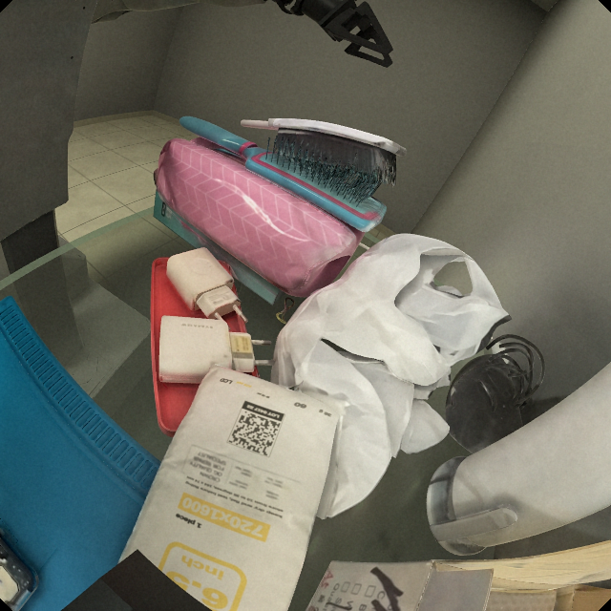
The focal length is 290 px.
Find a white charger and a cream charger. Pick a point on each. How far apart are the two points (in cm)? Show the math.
White charger: pixel (186, 365), depth ≈ 17.6 cm
Cream charger: pixel (190, 284), depth ≈ 22.5 cm
Difference across the image ≈ 5.9 cm
Depth difference = 22.5 - 17.6 = 4.9 cm
Straight-line distance = √(difference across the image² + depth difference²) = √(5.9² + 4.9²) = 7.7 cm
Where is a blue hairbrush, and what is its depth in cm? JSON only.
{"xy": [339, 197], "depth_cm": 22.2}
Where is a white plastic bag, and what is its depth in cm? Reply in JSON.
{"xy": [410, 346], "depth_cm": 22.7}
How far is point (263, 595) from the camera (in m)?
0.094
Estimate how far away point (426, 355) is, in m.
0.231
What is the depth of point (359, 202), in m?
0.218
